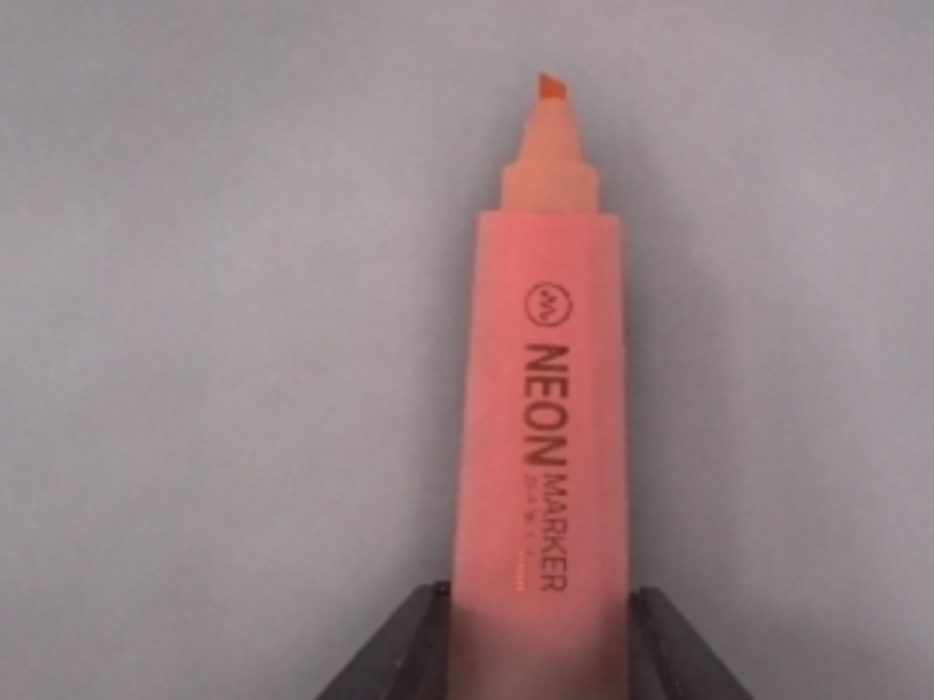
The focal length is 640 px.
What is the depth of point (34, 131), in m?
0.127
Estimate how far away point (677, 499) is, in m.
0.103
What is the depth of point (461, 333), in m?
0.113
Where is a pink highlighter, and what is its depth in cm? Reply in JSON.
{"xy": [555, 526], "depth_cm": 8.5}
